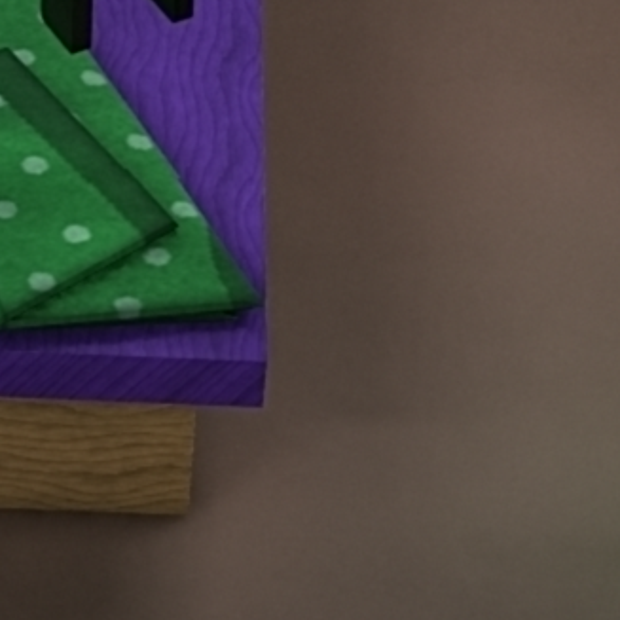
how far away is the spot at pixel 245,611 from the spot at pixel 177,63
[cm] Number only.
19.3
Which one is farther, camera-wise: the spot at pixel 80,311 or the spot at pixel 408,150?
spot at pixel 408,150
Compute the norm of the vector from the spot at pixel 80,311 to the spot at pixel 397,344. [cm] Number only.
17.8
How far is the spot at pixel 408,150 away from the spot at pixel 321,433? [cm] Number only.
15.8
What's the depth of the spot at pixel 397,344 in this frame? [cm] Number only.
120.7
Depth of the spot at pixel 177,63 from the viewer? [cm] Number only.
117.2
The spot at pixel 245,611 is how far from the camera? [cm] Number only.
110.6
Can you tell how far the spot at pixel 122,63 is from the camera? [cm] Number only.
116.9
